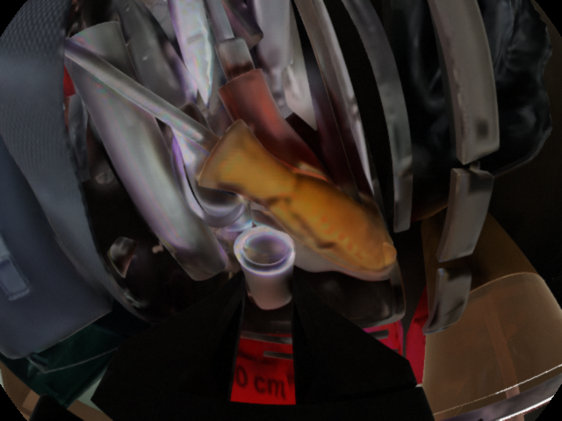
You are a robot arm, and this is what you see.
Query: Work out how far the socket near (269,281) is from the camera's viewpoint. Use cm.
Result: Roughly 10.1 cm.
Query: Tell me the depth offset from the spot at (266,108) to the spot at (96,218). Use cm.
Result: Roughly 6.5 cm.
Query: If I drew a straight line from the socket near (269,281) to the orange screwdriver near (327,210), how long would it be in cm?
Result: Roughly 4.8 cm.
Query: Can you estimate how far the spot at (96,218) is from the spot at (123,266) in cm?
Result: Roughly 9.6 cm.
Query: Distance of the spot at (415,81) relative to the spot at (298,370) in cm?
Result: Roughly 13.1 cm.
